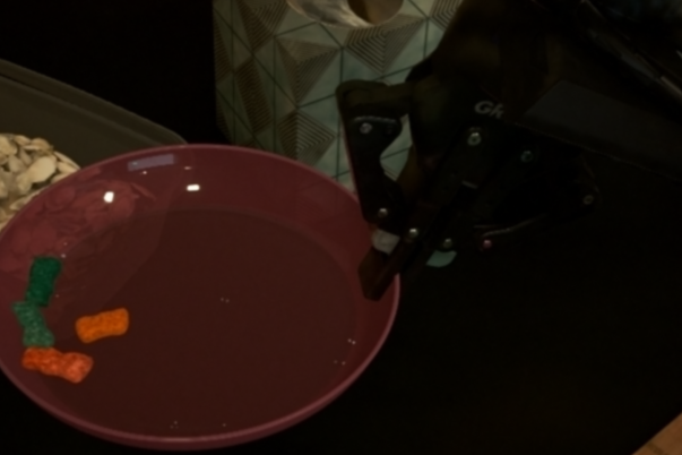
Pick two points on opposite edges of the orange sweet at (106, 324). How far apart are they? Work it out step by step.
Actual span ≈ 2.3 cm
Edges: (76, 332), (128, 319)
Span in the image = √((128 - 76)² + (332 - 319)²) = 54 px
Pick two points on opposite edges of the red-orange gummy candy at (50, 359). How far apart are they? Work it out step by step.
Actual span ≈ 3.0 cm
Edges: (25, 352), (89, 371)
Span in the image = √((89 - 25)² + (371 - 352)²) = 67 px
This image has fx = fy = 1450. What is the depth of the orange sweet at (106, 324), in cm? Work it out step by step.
Distance from the camera = focal length · actual span / span in the image = 1450 · 2.3 / 54 = 61.8 cm
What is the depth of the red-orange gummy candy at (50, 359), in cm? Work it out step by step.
Distance from the camera = focal length · actual span / span in the image = 1450 · 3.0 / 67 = 64.9 cm
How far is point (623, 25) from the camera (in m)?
0.535
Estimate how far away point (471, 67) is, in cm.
57.0
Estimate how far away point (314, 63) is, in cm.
78.7
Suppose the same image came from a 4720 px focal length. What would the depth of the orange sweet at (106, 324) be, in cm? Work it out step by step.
Distance from the camera = focal length · actual span / span in the image = 4720 · 2.3 / 54 = 201.0 cm
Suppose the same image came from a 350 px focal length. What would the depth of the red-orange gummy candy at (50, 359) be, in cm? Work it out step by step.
Distance from the camera = focal length · actual span / span in the image = 350 · 3.0 / 67 = 15.7 cm
